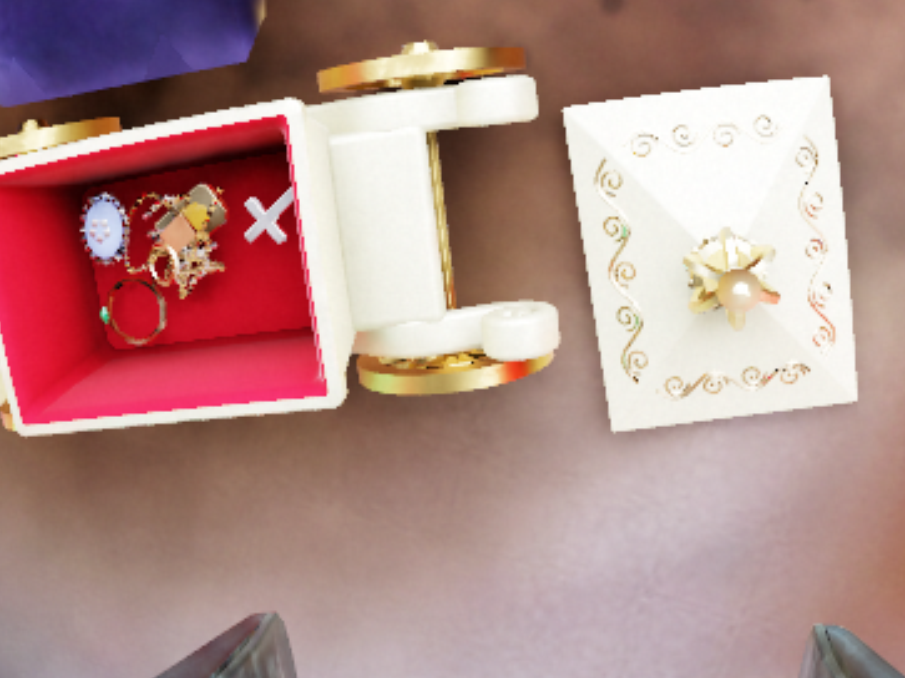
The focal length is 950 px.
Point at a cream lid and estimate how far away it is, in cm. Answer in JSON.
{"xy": [729, 188], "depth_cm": 25.0}
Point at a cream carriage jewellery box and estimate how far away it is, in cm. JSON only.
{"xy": [322, 282], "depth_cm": 19.5}
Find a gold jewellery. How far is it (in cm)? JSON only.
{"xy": [180, 228], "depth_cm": 21.6}
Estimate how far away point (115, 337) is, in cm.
23.8
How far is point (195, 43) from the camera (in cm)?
20.7
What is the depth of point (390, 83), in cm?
24.7
